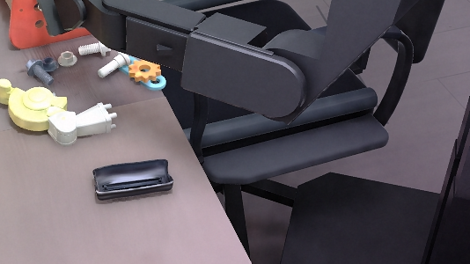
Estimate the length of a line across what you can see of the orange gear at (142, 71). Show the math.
Physical size ≈ 5.4 cm
Edge pixels: (128, 71), (161, 71)
Size in pixels = 161 - 128 = 33 px
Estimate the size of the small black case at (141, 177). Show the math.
Physical size ≈ 10.7 cm
Edge pixels: (95, 184), (168, 174)
Size in pixels = sqrt((168 - 95)^2 + (184 - 174)^2) = 74 px
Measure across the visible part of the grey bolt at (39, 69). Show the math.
Physical size ≈ 4.9 cm
Edge pixels: (26, 63), (51, 76)
Size in pixels = sqrt((51 - 26)^2 + (76 - 63)^2) = 28 px
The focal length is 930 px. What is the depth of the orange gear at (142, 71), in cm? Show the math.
Depth = focal length * physical size / size in pixels = 930 * 5.4 / 33 = 152.2 cm
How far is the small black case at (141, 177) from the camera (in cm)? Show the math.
Depth = focal length * physical size / size in pixels = 930 * 10.7 / 74 = 134.5 cm
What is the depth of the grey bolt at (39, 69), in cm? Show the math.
Depth = focal length * physical size / size in pixels = 930 * 4.9 / 28 = 162.8 cm
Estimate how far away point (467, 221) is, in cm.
150.7
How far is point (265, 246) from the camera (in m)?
2.180
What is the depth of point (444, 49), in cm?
277.5
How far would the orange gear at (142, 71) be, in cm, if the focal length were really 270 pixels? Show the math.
Depth = focal length * physical size / size in pixels = 270 * 5.4 / 33 = 44.2 cm
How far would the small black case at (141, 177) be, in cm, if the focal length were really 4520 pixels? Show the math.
Depth = focal length * physical size / size in pixels = 4520 * 10.7 / 74 = 653.6 cm
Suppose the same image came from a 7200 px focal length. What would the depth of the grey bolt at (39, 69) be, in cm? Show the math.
Depth = focal length * physical size / size in pixels = 7200 * 4.9 / 28 = 1260.0 cm
